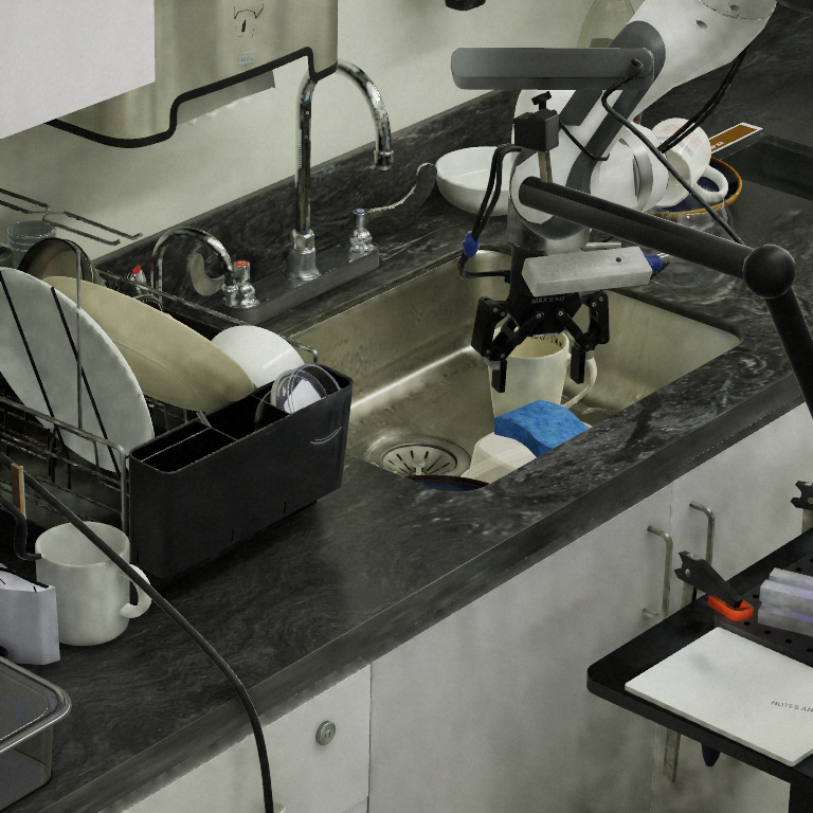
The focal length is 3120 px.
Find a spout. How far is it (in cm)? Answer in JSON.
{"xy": [301, 198], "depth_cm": 350.5}
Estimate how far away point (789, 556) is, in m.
3.288
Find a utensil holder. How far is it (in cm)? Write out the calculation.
Location: (226, 485)
Endpoints: (211, 410), (268, 525)
Apparent size = sqrt((268 - 211)^2 + (525 - 410)^2) = 128 px
Physical size: about 12.7 cm
Depth = focal length * physical size / apparent size = 3120 * 12.7 / 128 = 309.6 cm
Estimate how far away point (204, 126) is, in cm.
345.6
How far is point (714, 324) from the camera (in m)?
3.525
